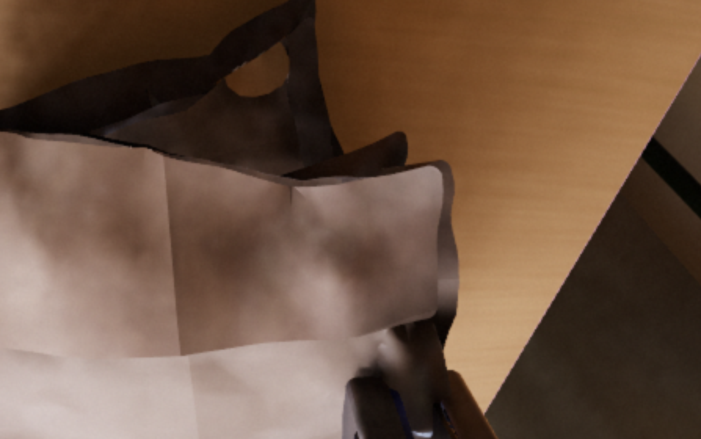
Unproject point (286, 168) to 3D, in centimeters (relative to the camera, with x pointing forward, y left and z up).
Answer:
(18.1, 1.2, 0.9)

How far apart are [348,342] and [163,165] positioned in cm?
4.3

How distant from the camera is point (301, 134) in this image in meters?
0.17

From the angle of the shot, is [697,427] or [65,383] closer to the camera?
[65,383]

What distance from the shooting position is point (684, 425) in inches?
36.16

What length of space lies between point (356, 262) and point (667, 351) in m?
0.92

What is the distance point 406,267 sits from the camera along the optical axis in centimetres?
14.5

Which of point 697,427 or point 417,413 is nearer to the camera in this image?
point 417,413

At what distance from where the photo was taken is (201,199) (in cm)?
14.0

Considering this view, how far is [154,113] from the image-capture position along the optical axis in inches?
5.91

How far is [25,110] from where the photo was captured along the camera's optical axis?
14.1 cm

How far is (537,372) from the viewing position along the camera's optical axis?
2.996 ft

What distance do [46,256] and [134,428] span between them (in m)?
0.04

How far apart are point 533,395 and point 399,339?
76.1 cm

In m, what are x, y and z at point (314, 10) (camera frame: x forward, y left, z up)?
(0.160, 0.006, 0.034)

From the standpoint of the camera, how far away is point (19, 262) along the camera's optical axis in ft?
0.44

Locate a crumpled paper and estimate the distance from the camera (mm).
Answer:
(57, 303), 135 mm
